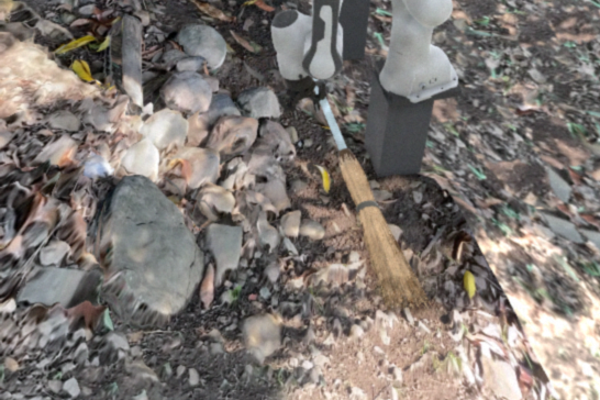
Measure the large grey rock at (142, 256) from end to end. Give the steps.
True size ≈ 30.2 cm
Edge pixels: (102, 215), (188, 302)
Apparent size = sqrt((188 - 102)^2 + (302 - 215)^2) = 122 px
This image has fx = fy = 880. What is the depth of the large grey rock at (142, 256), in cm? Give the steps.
Depth = focal length * true size / apparent size = 880 * 30.2 / 122 = 217.8 cm
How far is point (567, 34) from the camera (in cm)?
355.0
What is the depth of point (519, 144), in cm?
305.2
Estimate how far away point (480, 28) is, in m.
3.480
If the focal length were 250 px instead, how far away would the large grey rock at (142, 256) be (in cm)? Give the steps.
Depth = focal length * true size / apparent size = 250 * 30.2 / 122 = 61.9 cm
